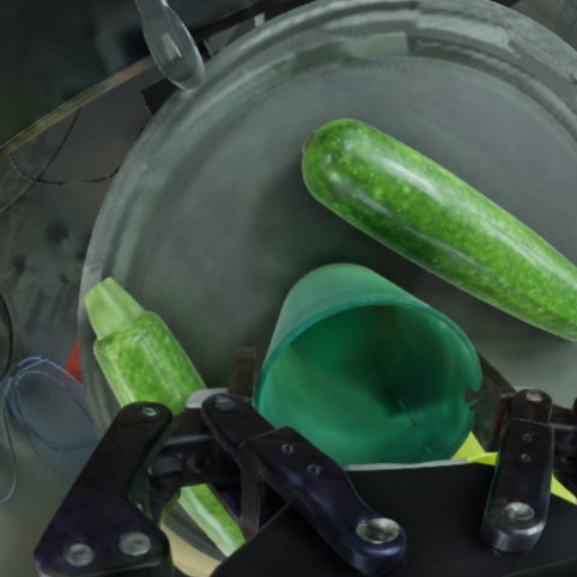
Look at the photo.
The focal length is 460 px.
Which is further into the scene, the green zucchini at pixel (497, 260) or the surface at (74, 283)? -> I'd go with the surface at (74, 283).
Estimate the depth separation of the surface at (374, 372) relative to the surface at (457, 193). Use mm. -> My estimate is 41 mm.
Check whether the distance from the camera to the surface at (332, 486) is below 34 mm. Answer yes or no. -> no
What's the distance to the surface at (260, 30) from the camera position? Use mm. -> The surface at (260, 30) sits about 182 mm away.
